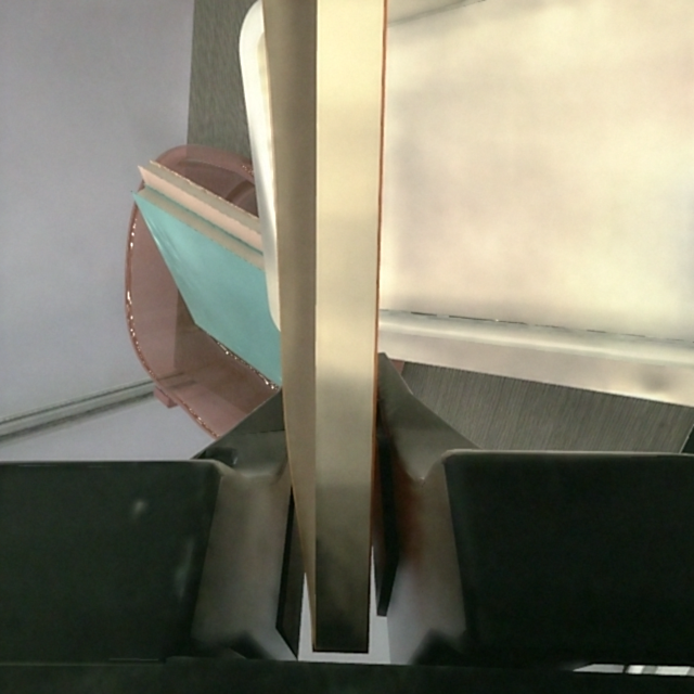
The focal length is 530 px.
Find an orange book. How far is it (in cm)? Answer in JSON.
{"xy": [337, 474], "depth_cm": 6.4}
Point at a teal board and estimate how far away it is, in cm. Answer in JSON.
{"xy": [245, 319], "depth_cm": 63.5}
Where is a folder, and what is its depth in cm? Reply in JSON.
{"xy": [247, 226], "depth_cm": 52.7}
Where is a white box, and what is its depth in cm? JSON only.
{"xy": [544, 363], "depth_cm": 23.7}
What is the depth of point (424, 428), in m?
0.091
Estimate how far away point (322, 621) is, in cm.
6.8
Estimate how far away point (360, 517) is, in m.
0.065
